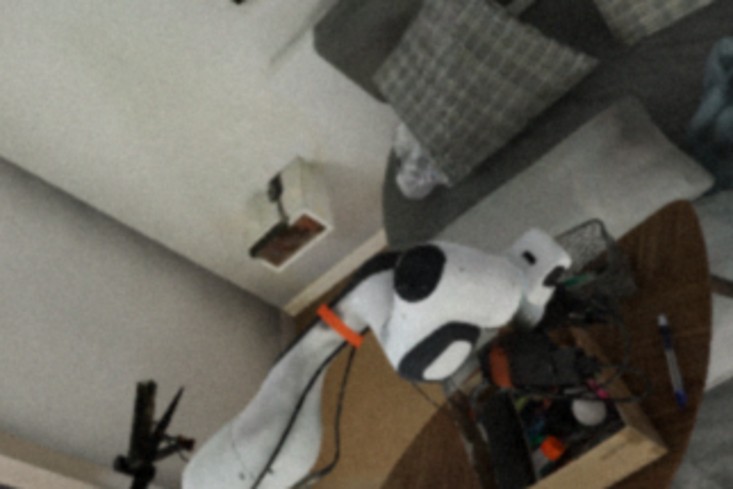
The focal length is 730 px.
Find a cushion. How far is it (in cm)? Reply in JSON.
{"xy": [449, 89], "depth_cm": 204.7}
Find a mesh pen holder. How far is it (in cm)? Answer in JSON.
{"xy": [622, 260], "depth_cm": 109.8}
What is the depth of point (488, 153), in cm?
207.8
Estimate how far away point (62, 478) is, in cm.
214.8
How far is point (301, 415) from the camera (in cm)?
90.1
